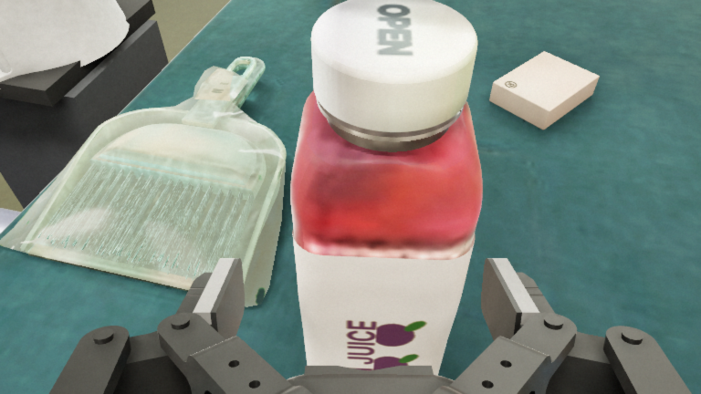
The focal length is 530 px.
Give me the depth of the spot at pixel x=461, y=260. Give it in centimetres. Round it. 16 centimetres
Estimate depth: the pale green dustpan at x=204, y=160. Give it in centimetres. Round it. 34 centimetres
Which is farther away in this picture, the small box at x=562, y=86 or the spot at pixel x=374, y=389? The small box at x=562, y=86
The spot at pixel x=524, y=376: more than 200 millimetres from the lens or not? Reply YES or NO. NO
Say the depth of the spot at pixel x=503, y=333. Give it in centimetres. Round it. 16 centimetres
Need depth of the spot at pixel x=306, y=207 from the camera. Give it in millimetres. 149 millimetres
